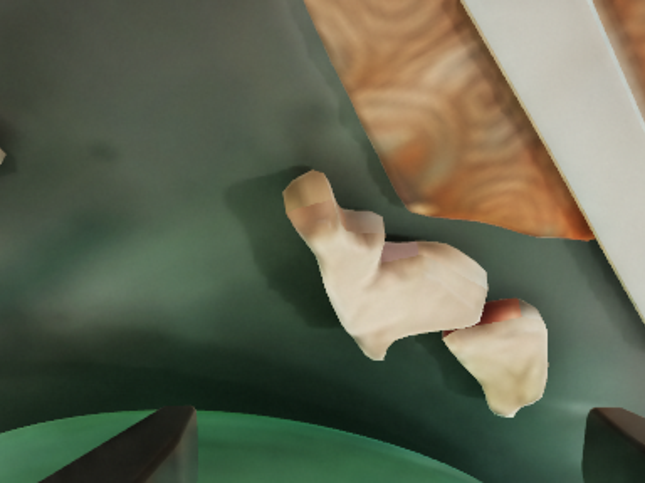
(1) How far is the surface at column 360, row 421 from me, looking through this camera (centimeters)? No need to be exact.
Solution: 22 cm or so.
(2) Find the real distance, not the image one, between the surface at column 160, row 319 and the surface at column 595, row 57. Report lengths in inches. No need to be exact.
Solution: 4 in
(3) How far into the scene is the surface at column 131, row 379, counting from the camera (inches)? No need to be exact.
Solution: It's about 8 in away.
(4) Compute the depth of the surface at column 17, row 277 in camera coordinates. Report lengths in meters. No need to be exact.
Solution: Close to 0.19 m.
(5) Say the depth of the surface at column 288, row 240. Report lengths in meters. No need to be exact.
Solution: Its depth is about 0.18 m.
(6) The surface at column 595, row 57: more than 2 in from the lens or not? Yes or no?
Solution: yes
